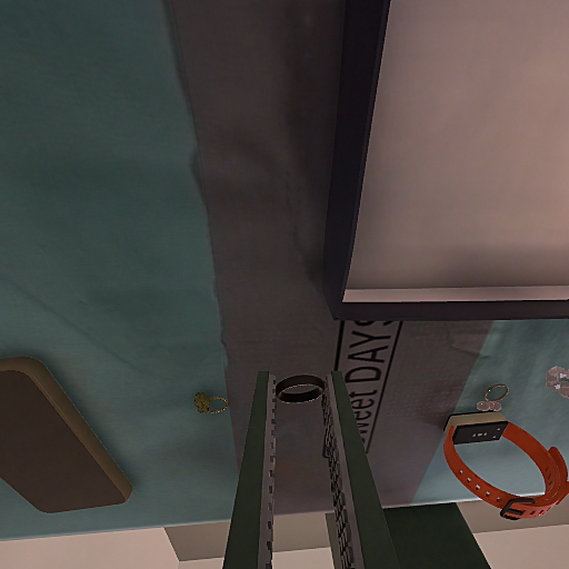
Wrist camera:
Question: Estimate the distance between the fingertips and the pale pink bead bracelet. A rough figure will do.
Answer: 20 centimetres.

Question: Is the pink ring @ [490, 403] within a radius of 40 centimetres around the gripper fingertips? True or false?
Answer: True.

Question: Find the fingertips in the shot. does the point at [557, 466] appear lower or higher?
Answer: Lower.

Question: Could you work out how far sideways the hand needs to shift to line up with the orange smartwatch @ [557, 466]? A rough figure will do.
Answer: Right by 18 centimetres.

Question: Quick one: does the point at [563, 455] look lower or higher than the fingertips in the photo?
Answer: Lower.

